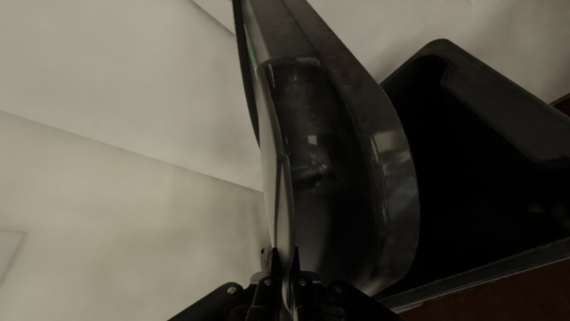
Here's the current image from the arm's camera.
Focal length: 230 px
(1) Tell me which of the point at (22, 108) and the point at (319, 81) sits nearer to the lens.
Solution: That's the point at (319, 81).
(2) How far does the point at (436, 310) lie from the point of view of this shot? Roughly is fine.
Solution: 103 cm or so.
(3) Find the depth of the point at (101, 109). Roughly is fine.
Solution: Looks like 65 cm.
